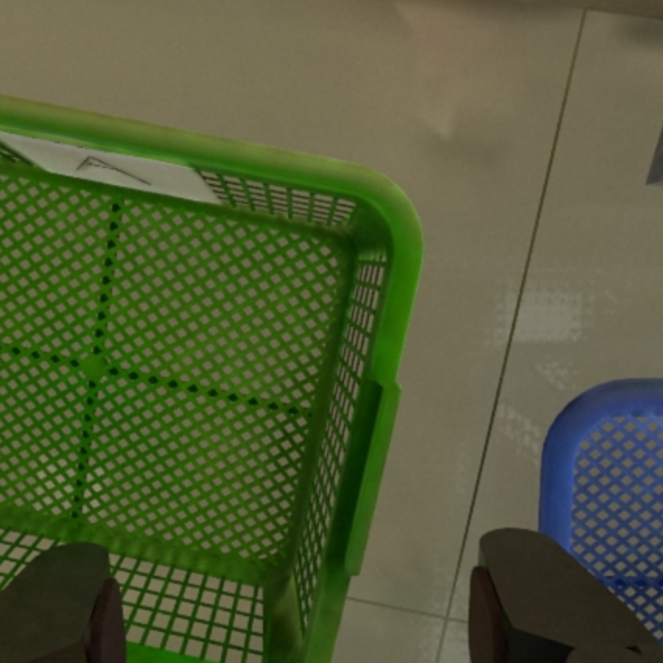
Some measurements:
### Range to the blue basket at (576,414)? (Unit: cm) Number only.
30.8

### What depth does the camera see the green basket at (123,175) at? (Unit: cm) Number only.
35.2

### Along the viewing direction, how far away is the spot at pixel (103,391)? (Unit: cm) Number only.
40.8

### camera to the spot at pixel (70,248) distance pls
(Unit: cm) Number only.
40.1

### For this image, determine the depth of the spot at pixel (472,626). (Unit: cm) Number only.
17.6

### Which is the far one, the spot at pixel (592,624) or the spot at pixel (346,305)?
spot at pixel (346,305)

### Camera-to-spot at pixel (0,243) range? (Unit: cm) Number only.
40.2

